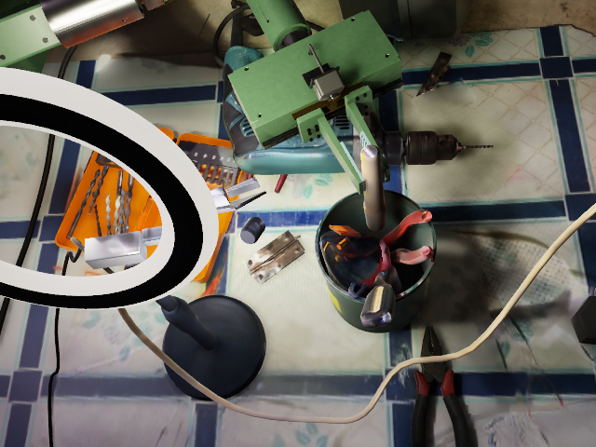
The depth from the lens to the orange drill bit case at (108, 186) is 33.5 inches.
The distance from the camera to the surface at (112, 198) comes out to 33.1 inches.
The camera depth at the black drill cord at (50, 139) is 33.3 inches.
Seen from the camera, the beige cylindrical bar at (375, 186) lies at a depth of 22.2 inches.
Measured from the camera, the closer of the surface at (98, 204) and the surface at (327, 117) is the surface at (327, 117).
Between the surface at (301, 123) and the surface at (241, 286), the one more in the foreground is the surface at (301, 123).
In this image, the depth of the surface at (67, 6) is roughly 24.3 inches.
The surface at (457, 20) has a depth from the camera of 32.2 inches.
